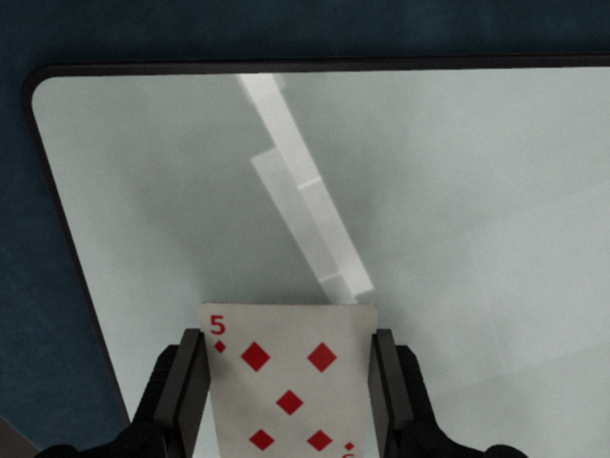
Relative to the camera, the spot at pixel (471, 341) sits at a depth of 197mm.
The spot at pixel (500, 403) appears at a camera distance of 219mm.
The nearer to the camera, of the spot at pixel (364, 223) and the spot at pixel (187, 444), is the spot at pixel (187, 444).
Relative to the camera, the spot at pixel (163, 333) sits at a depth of 188mm.
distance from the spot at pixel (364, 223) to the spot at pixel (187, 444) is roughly 95mm
